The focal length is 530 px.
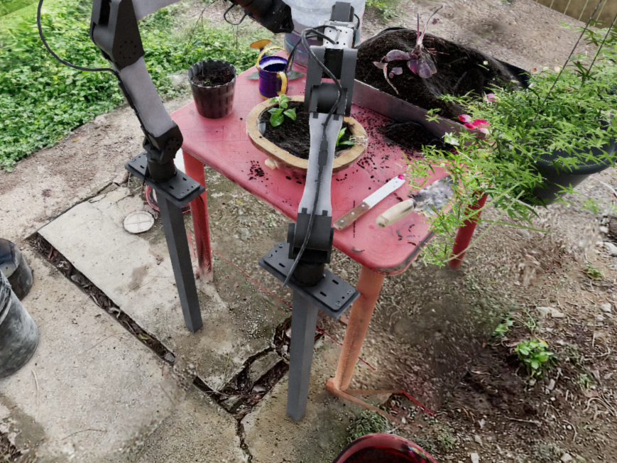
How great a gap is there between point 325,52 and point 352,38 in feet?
0.557

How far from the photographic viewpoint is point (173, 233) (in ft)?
4.578

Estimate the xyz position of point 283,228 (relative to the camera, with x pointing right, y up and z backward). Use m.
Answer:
(-0.103, 0.013, -2.137)

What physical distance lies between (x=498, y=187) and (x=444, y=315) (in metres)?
1.298

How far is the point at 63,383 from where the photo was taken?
166.0 cm

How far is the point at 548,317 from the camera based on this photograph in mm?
1938

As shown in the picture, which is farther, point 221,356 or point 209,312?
point 209,312

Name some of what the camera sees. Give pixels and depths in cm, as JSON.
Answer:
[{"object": "uprooted purple plant", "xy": [428, 64], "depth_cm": 141.7}, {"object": "kitchen knife", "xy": [382, 192], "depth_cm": 128.1}, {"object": "black flower pot", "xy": [206, 75], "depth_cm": 144.0}]

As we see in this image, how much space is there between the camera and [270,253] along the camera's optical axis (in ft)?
3.679

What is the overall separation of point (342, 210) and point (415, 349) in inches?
30.69

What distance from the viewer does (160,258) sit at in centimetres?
199.5

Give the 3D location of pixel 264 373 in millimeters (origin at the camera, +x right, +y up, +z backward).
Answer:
(-145, -464, -1706)

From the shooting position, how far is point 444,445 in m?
1.585

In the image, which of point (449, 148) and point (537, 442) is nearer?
point (449, 148)

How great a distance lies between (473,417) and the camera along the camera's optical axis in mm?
1661

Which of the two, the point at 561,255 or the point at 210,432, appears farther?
the point at 561,255

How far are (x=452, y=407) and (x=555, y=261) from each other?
0.798 m

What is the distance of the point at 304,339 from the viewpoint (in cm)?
123.4
